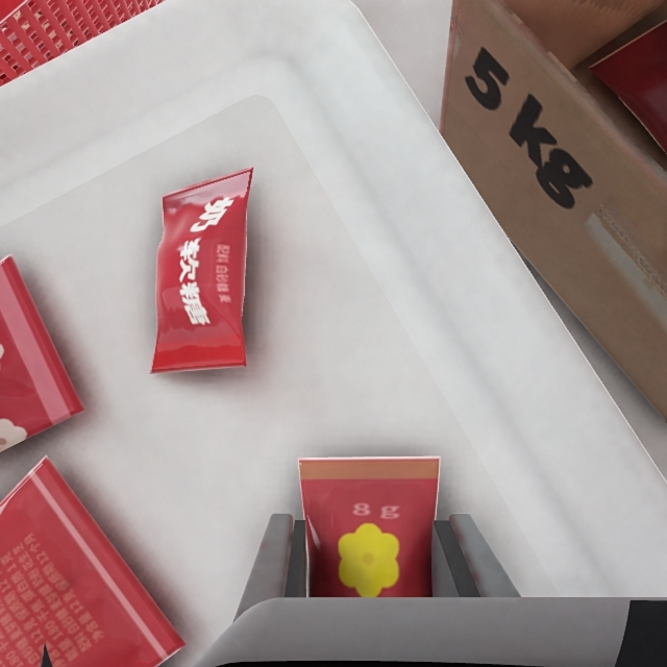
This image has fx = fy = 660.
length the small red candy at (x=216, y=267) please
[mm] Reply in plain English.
Probably 45 millimeters.

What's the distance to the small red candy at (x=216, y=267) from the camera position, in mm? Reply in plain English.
That's 143 millimeters.

